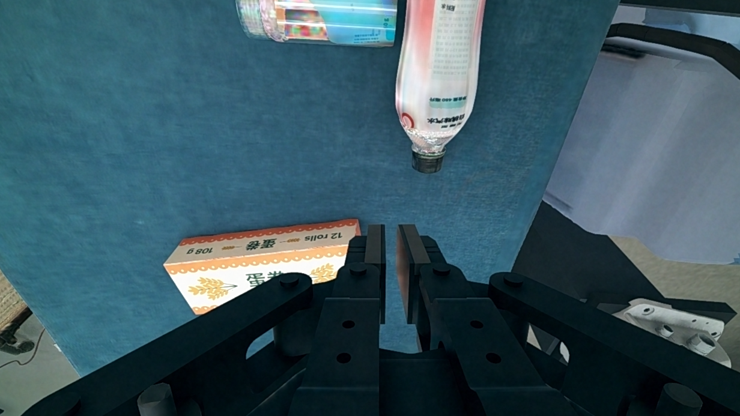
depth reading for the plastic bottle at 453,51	25 centimeters
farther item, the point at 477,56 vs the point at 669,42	the point at 669,42
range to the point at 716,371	6 centimeters
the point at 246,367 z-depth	8 centimeters
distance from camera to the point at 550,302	8 centimeters
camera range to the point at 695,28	70 centimeters
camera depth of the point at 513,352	6 centimeters
